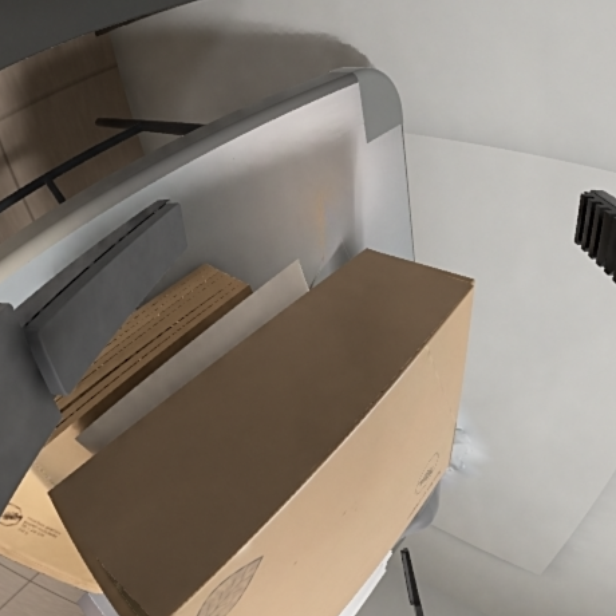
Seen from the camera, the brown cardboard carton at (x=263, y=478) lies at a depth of 172 mm.
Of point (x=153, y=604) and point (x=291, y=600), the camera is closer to point (x=153, y=604).
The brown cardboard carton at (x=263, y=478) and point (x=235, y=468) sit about 14 mm from each other.
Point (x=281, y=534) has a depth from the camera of 167 mm.
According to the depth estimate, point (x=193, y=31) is 731 mm from the camera.
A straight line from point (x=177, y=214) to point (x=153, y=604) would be 132 mm long.
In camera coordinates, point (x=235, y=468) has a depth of 178 mm.
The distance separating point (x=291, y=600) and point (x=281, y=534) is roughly 68 mm.
